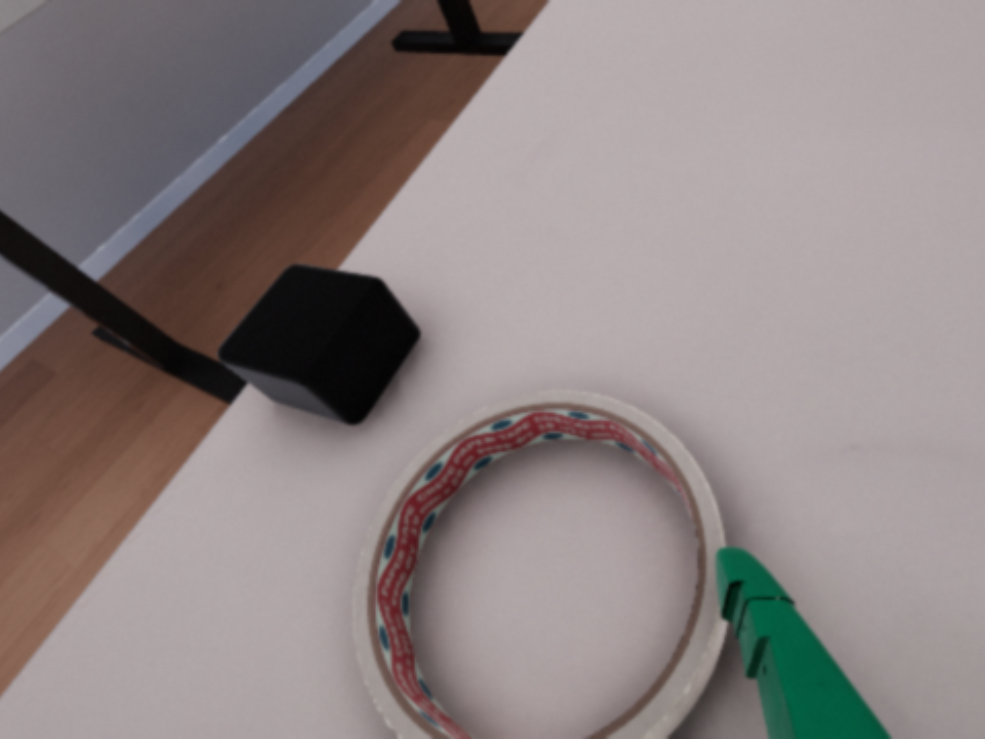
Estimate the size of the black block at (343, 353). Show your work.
True span ~ 5.3 cm
Edges: (264, 293), (387, 387)
Span in pixels = sqrt((387 - 264)**2 + (387 - 293)**2) = 155 px
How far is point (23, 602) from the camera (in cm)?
114.5
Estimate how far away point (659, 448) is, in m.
0.148
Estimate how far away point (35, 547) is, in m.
1.217
